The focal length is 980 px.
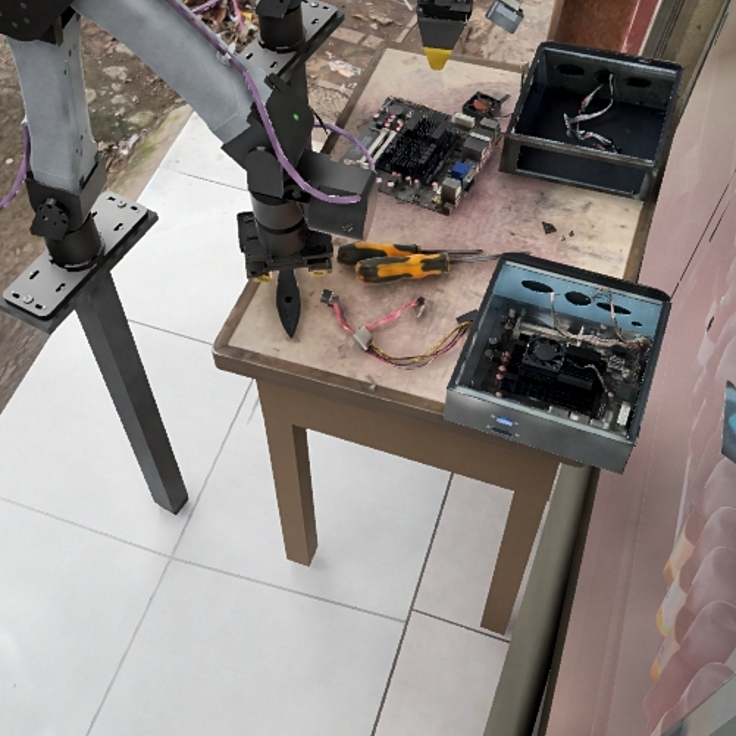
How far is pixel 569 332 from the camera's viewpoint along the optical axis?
1070 millimetres

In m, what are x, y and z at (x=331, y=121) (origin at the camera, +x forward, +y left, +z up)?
(2.272, 0.085, 0.568)

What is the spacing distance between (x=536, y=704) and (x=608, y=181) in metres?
0.765

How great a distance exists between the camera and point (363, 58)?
95.10 inches

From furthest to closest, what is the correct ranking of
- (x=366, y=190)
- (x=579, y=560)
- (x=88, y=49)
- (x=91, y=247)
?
(x=88, y=49) > (x=579, y=560) > (x=91, y=247) > (x=366, y=190)

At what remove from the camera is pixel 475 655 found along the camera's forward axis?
1533mm

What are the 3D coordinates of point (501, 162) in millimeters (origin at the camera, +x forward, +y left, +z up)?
(1253, -169, 260)

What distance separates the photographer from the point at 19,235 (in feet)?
6.999

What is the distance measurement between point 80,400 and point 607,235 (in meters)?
1.034

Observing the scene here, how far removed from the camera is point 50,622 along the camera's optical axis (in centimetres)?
154.9

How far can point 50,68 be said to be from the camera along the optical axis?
91.2 centimetres

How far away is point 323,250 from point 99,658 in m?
0.828

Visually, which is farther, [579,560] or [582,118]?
[579,560]

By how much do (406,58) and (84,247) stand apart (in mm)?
563

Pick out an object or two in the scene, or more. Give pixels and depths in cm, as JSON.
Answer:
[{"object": "black mini pc case", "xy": [551, 350], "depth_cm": 105.1}, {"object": "black handled cleaning brush", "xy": [290, 319], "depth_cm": 112.8}, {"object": "empty black pc case", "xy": [603, 109], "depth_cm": 133.3}, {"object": "long yellow handled screwdriver", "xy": [407, 266], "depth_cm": 114.7}]

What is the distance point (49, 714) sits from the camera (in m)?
1.467

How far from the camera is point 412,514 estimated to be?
5.583 ft
